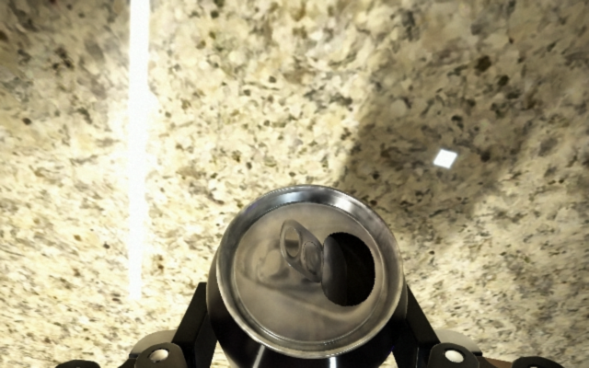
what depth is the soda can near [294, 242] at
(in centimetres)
~11.5 cm
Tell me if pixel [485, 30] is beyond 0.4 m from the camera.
no
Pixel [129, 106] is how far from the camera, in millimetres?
~204 mm
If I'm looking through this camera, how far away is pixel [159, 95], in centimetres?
~19.9 cm
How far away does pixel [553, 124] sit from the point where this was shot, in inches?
~7.8 in
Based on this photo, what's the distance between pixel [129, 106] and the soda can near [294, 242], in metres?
~0.141 m
